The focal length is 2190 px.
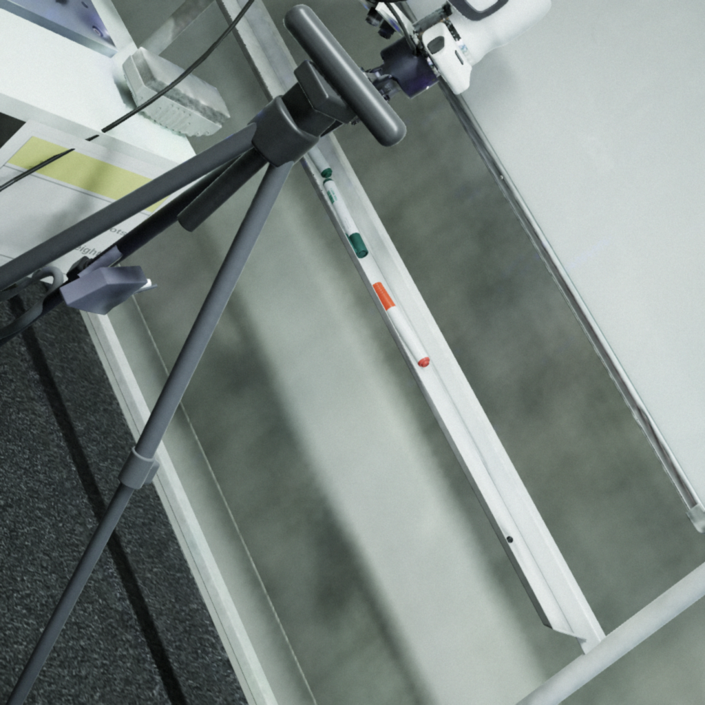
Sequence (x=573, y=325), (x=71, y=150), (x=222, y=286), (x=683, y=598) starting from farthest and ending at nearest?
(x=573, y=325), (x=683, y=598), (x=71, y=150), (x=222, y=286)

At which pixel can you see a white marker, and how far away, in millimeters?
(351, 228), 3004 millimeters

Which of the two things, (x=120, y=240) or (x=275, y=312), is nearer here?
(x=120, y=240)

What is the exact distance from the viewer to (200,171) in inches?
88.30

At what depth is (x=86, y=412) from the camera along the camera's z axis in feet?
11.723

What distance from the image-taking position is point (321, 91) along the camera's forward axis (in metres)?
2.199

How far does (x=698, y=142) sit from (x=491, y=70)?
0.350 metres

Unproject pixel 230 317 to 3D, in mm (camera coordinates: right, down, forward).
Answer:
(-200, -58, 3575)

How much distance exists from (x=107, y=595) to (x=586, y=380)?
2.573ft

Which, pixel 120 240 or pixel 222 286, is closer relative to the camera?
pixel 222 286

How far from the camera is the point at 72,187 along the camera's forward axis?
8.270 ft

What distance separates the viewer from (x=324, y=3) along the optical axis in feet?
11.831

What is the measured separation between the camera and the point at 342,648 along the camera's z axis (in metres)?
3.287

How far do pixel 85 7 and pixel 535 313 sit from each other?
89.3 cm

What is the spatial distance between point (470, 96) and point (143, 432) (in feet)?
2.837

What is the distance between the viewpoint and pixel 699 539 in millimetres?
2969

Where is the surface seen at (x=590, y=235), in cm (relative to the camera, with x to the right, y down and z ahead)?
(30.7, -15.0, 281.8)

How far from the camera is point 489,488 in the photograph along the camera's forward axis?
2.808 meters
